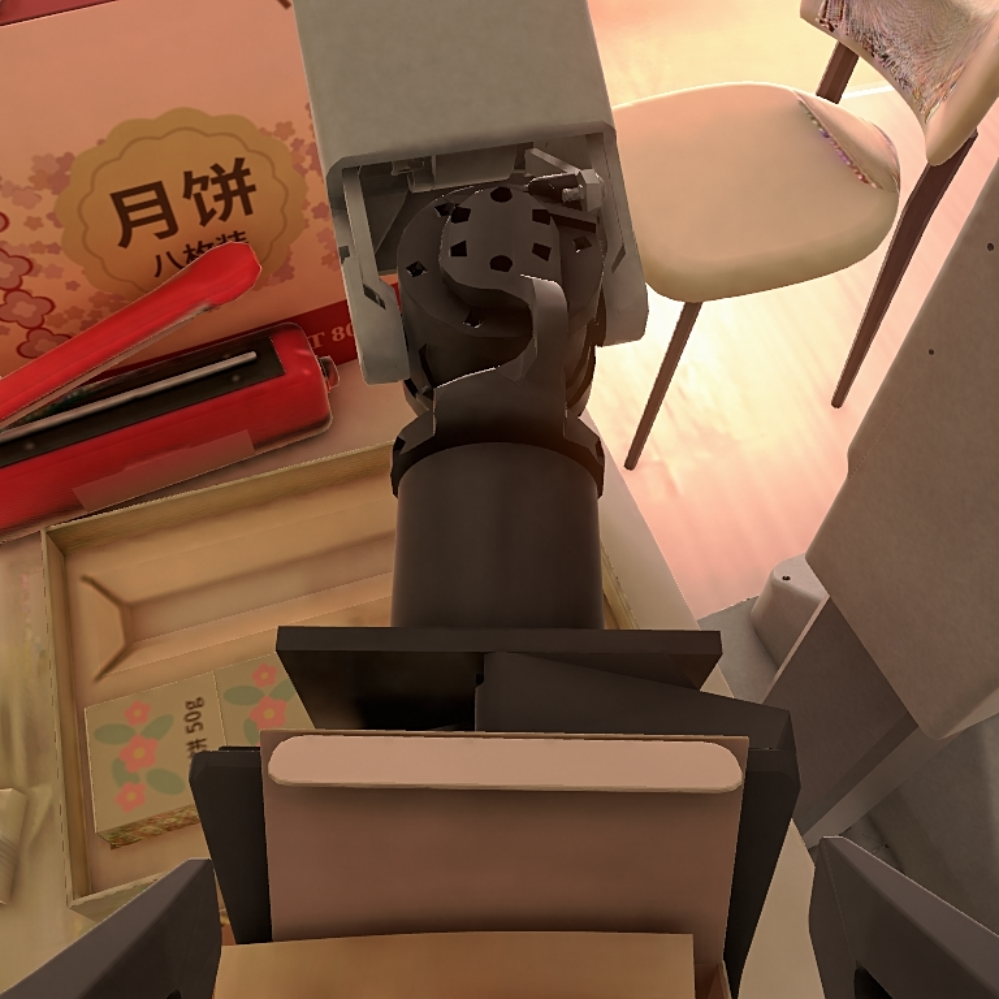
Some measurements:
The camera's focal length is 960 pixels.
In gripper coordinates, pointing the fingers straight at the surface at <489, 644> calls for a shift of 0.004 m to the left and 0.021 m down.
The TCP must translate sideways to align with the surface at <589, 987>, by 0.014 m to the right.
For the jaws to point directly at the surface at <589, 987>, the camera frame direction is down.
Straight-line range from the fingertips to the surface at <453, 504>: 0.135 m.
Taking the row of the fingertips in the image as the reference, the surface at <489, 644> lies above it.
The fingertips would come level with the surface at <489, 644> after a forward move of 0.100 m.
